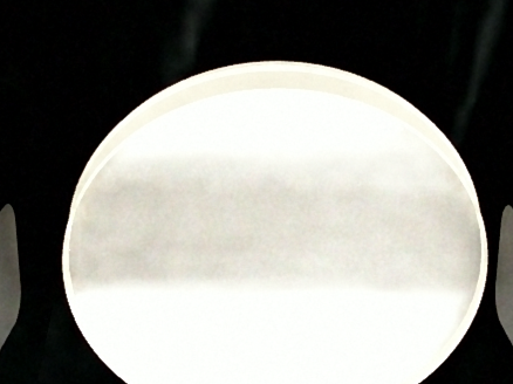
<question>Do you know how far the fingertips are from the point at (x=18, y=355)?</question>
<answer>The gap from the gripper tips to the point at (x=18, y=355) is around 6.4cm.</answer>
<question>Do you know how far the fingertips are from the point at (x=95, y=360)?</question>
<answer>The gap from the gripper tips to the point at (x=95, y=360) is around 5.2cm.</answer>
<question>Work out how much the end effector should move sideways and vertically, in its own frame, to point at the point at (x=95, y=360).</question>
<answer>To center the point at (x=95, y=360) on the tool axis, the gripper moves 3.6cm left and 3.4cm down.</answer>
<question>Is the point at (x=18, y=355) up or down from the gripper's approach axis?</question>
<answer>In the end effector's frame, pointing straight at the point at (x=18, y=355) requires the gripper to move down.</answer>
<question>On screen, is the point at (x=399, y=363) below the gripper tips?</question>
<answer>Yes.</answer>
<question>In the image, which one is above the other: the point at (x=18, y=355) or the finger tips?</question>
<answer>The finger tips appear above the point at (x=18, y=355) in the image.</answer>
